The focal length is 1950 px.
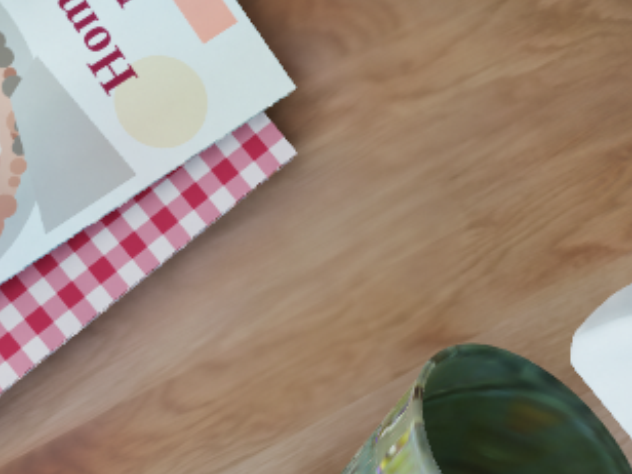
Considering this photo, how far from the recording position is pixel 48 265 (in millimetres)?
919

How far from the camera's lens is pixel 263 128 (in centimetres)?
94.6

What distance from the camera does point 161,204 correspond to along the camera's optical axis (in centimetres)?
93.2

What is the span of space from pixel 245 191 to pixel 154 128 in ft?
0.177

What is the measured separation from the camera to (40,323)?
0.915 meters

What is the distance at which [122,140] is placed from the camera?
0.922 m

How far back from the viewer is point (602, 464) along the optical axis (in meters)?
0.873

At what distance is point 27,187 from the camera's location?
0.911 meters

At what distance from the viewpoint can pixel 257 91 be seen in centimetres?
93.6

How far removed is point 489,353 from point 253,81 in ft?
0.596

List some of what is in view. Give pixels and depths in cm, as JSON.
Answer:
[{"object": "red checked book", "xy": [13, 331], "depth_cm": 91.2}]

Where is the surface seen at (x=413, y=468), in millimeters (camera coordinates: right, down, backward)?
(39, 94, -795)

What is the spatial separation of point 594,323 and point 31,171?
29.8 cm

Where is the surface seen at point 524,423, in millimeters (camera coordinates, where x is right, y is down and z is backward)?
(94, 84, -886)

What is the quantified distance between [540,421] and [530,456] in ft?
0.061
